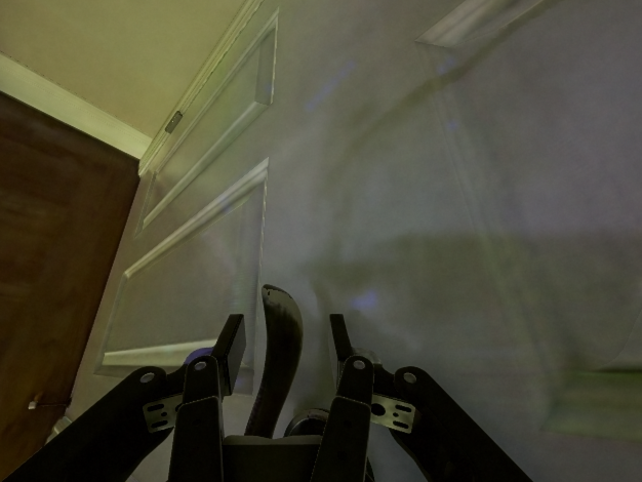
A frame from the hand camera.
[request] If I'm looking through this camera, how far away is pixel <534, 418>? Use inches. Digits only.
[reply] 3.9
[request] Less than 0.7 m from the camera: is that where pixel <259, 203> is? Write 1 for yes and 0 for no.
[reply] 1
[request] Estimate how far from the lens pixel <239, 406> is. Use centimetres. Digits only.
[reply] 19.6
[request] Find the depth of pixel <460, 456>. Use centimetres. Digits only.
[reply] 7.1
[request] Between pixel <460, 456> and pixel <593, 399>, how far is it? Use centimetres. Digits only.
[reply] 6.5
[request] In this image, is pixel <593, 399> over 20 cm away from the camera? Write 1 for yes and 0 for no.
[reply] 0
